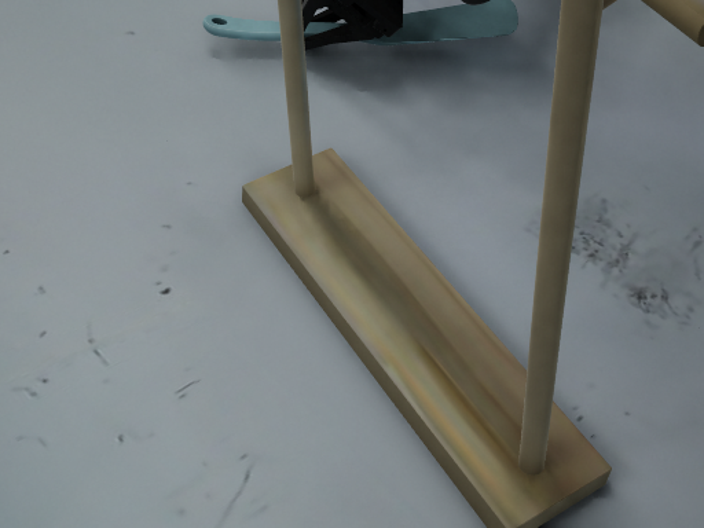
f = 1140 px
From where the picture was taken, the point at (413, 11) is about 101 cm away.
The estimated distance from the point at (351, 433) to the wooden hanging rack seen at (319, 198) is 19 cm.
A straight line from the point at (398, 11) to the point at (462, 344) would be 30 cm long.
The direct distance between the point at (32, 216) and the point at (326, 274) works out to 24 cm.
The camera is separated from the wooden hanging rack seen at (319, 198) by 84 cm.
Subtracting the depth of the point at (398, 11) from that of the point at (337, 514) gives -21 cm.
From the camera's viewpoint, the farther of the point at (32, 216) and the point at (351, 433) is the point at (32, 216).
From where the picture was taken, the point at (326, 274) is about 80 cm away.
